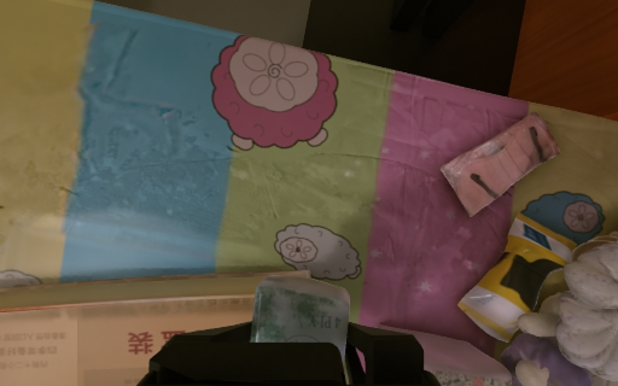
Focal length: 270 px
Looking at this photo, what's the depth of the pink packet at (x=490, y=164)?
around 9.2 in

Which lies at the greater depth: pixel (x=257, y=345) or pixel (x=3, y=346)?
pixel (x=3, y=346)

How far off is pixel (x=64, y=310) from the pink packet at (x=490, y=164)?
around 15.1 in

